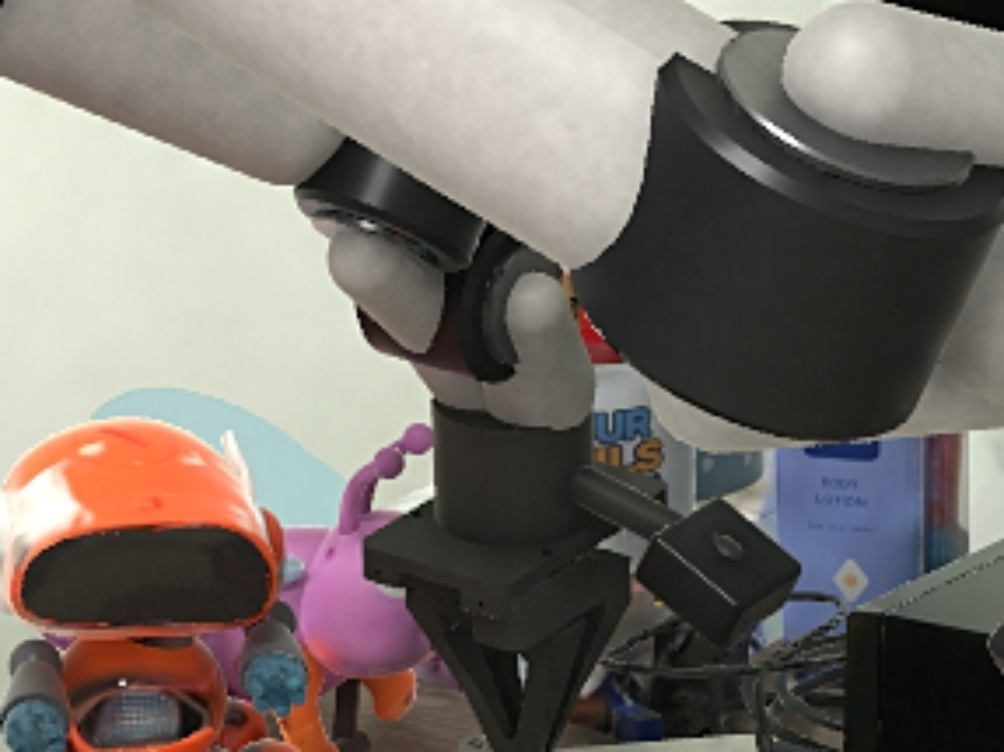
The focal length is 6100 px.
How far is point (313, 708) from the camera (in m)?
2.243
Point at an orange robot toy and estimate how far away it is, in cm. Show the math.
Position in the image: (131, 536)
Edges: (3, 694), (307, 694)
Size in pixels = 307 - 3 = 304 px
True size: about 10.3 cm
Depth = focal length * true size / size in pixels = 6100 * 10.3 / 304 = 206.7 cm
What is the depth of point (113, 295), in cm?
253.3
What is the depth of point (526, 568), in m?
2.116
